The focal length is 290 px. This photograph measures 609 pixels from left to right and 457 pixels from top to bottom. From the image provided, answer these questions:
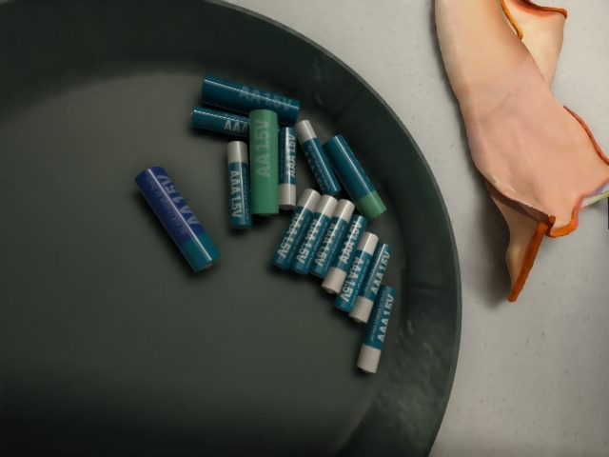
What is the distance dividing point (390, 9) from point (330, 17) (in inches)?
2.10

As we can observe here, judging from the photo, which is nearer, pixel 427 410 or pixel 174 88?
pixel 427 410

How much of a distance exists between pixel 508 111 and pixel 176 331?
0.265m

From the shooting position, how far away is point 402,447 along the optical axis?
0.423 ft

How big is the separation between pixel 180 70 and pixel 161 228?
86mm

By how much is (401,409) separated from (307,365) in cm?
4.9

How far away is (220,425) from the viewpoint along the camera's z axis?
5.08 inches

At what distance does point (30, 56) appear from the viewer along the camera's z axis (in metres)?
0.123

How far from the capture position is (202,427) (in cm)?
12.7

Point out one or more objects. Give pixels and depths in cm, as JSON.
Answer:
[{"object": "battery", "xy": [337, 272], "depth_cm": 14.8}, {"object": "peach folded sheet", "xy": [547, 158], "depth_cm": 22.6}]

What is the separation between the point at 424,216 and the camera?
16.0 cm

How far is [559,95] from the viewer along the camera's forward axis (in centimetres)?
25.6

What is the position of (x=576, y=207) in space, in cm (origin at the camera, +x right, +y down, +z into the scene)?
(20.5, -1.6, 21.7)

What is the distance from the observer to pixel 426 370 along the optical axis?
142mm

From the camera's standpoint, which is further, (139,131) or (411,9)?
(411,9)

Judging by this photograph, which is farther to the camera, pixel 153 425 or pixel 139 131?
pixel 139 131

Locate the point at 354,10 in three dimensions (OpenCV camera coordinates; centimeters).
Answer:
(3.6, -15.5, 20.5)

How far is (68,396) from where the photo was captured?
115mm
